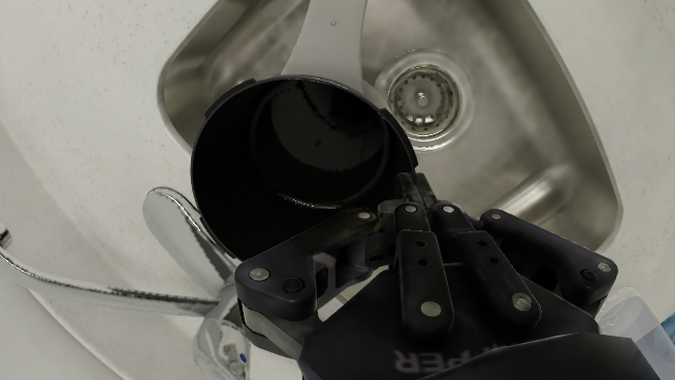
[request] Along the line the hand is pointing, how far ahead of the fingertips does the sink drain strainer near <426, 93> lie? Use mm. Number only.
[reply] 243
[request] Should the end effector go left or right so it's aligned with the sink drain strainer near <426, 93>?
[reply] right
